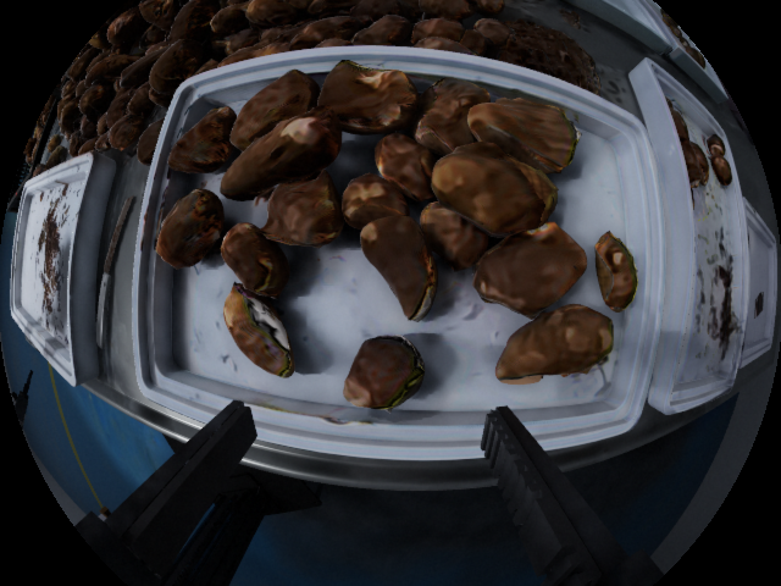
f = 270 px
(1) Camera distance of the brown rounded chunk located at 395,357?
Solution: 0.155m
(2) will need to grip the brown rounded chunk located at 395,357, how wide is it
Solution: 0.043m
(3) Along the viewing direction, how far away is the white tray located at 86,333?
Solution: 0.182m
